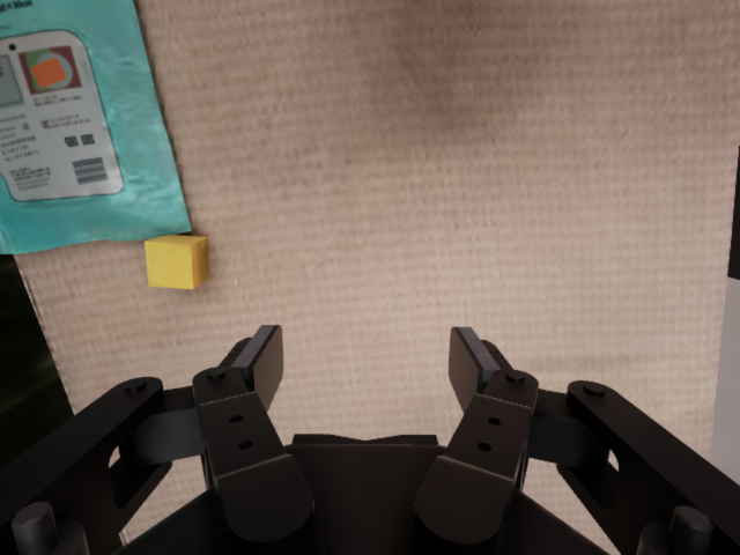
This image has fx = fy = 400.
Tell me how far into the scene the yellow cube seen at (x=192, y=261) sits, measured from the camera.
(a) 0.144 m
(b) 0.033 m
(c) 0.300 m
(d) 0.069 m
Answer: (c) 0.300 m
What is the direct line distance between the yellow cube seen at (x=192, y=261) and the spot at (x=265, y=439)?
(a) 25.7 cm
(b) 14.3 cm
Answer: (a) 25.7 cm
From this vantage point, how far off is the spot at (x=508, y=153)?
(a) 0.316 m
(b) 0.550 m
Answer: (a) 0.316 m
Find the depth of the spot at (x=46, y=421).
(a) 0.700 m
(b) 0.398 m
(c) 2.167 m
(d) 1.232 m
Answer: (b) 0.398 m
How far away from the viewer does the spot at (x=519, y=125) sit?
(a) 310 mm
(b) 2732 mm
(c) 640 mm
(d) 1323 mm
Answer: (a) 310 mm
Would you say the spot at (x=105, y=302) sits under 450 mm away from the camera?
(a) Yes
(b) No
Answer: (a) Yes
